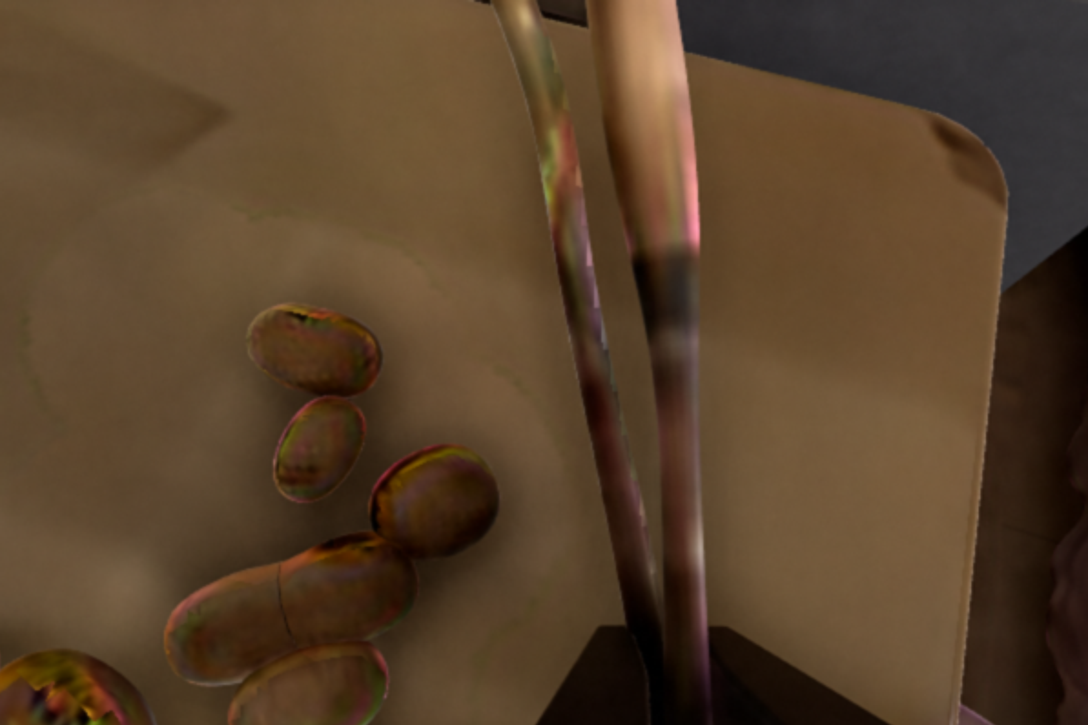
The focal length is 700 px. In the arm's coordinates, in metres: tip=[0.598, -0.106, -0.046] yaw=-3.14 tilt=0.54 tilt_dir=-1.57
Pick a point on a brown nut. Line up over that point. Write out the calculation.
Brown nut: pixel (449, 518)
Going straight down, the gripper lands at: (640, 666)
Offset right in the image ≈ -0.026 m
Offset up in the image ≈ 0.017 m
Image right, in the arm's axes = (cos(yaw), sin(yaw)) = (cos(-3.14), sin(-3.14)) = (-1.000, -0.002)
Image up, in the arm's axes = (-sin(yaw), cos(yaw)) = (0.002, -1.000)
Move = offset right · image right + offset up · image up = -0.026 · (-1.000, -0.002) + 0.017 · (0.002, -1.000) = (0.026, -0.017) m
Target = tip + move = (0.598, -0.106) + (0.026, -0.017) = (0.624, -0.123) m
Length of the move = √(0.026² + (-0.017)²) = 0.031 m
Lined up before the move (within 0.02 m)? 0.031 ≥ 0.02, so no
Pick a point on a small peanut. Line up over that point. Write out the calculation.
Small peanut: pixel (297, 470)
Going straight down, the gripper lands at: (640, 666)
Offset right in the image ≈ -0.048 m
Offset up in the image ≈ 0.024 m
Image right, in the arm's axes = (cos(yaw), sin(yaw)) = (cos(-3.14), sin(-3.14)) = (-1.000, -0.002)
Image up, in the arm's axes = (-sin(yaw), cos(yaw)) = (0.002, -1.000)
Move = offset right · image right + offset up · image up = -0.048 · (-1.000, -0.002) + 0.024 · (0.002, -1.000) = (0.048, -0.024) m
Target = tip + move = (0.598, -0.106) + (0.048, -0.024) = (0.646, -0.130) m
Length of the move = √(0.048² + (-0.024)²) = 0.054 m
Lined up before the move (within 0.02 m)? 0.054 ≥ 0.02, so no
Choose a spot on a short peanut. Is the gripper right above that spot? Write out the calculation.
Short peanut: pixel (347, 352)
Going straight down, the gripper lands at: (640, 666)
Offset right in the image ≈ -0.042 m
Offset up in the image ≈ 0.041 m
Image right, in the arm's axes = (cos(yaw), sin(yaw)) = (cos(-3.14), sin(-3.14)) = (-1.000, -0.002)
Image up, in the arm's axes = (-sin(yaw), cos(yaw)) = (0.002, -1.000)
Move = offset right · image right + offset up · image up = -0.042 · (-1.000, -0.002) + 0.041 · (0.002, -1.000) = (0.042, -0.041) m
Target = tip + move = (0.598, -0.106) + (0.042, -0.041) = (0.640, -0.147) m
Length of the move = √(0.042² + (-0.041)²) = 0.059 m
Lined up (within 0.02 m)? 0.059 ≥ 0.02, so no
